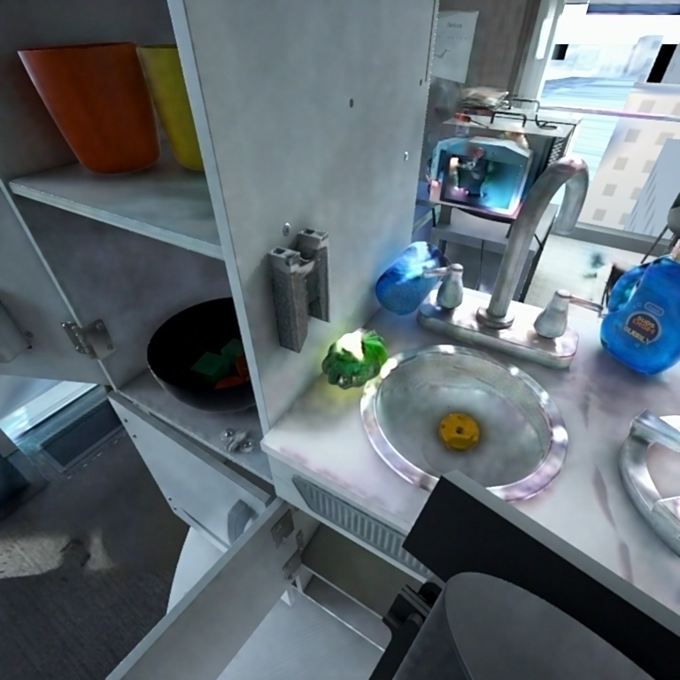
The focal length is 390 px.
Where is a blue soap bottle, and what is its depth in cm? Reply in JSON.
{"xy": [648, 320], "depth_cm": 33.3}
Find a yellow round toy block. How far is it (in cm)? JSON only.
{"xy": [453, 436], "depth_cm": 36.6}
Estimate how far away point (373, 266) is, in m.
0.39
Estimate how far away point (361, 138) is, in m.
0.29
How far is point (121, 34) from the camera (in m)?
0.35
